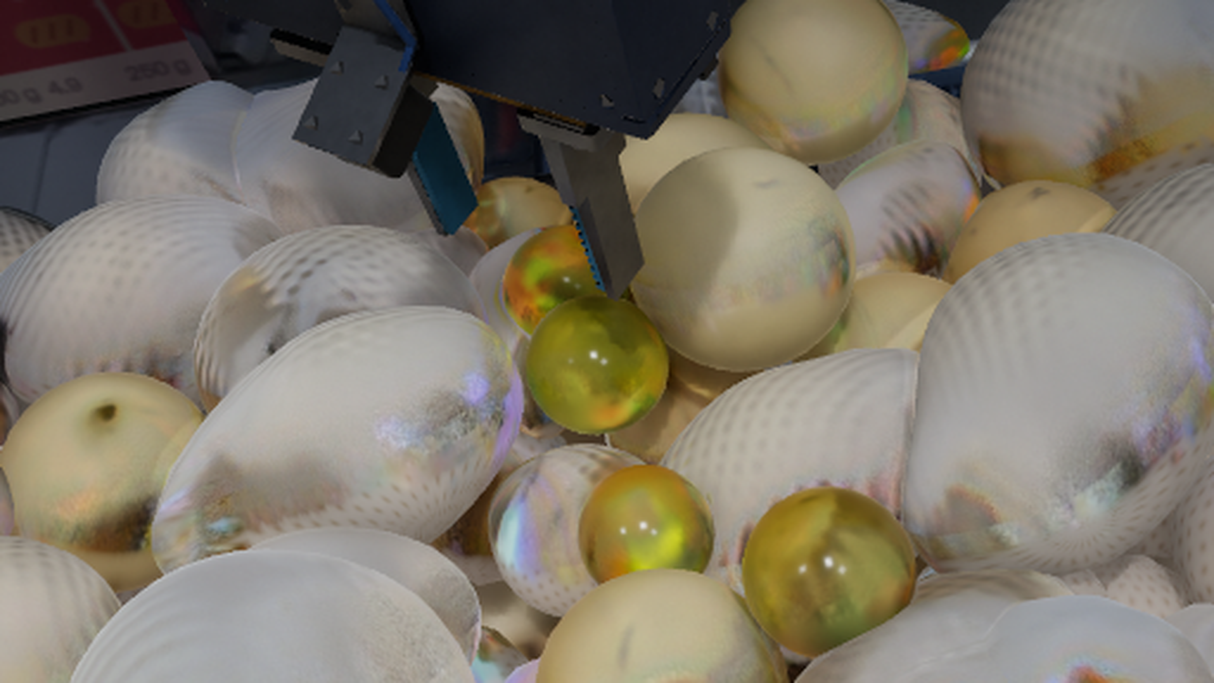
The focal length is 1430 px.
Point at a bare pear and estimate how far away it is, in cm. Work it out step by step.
Pixel: (714, 288)
Edge pixels: (743, 147), (743, 372)
Size in the image = 372 − 147 = 225 px
Physical size ≈ 8.1 cm
Depth = focal length × physical size / size in the image = 1430 × 8.1 / 225 = 51.5 cm
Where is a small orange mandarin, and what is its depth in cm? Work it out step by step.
Pixel: (617, 537)
Edge pixels: (576, 529), (710, 514)
Size in the image = √((710 − 576)² + (529 − 514)²) = 135 px
Physical size ≈ 4.4 cm
Depth = focal length × physical size / size in the image = 1430 × 4.4 / 135 = 46.6 cm
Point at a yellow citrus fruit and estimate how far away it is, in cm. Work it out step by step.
Pixel: (833, 577)
Edge pixels: (747, 604), (903, 526)
Size in the image = √((903 − 747)² + (604 − 526)²) = 174 px
Physical size ≈ 5.2 cm
Depth = focal length × physical size / size in the image = 1430 × 5.2 / 174 = 42.7 cm
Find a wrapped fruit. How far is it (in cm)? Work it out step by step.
Pixel: (1096, 349)
Edge pixels: (1055, 575), (1062, 234)
Size in the image = √((1062 − 1055)² + (575 − 234)²) = 341 px
Physical size ≈ 10.9 cm
Depth = focal length × physical size / size in the image = 1430 × 10.9 / 341 = 45.7 cm
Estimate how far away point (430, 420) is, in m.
0.434
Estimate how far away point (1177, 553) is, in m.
0.482
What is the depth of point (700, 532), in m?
0.459
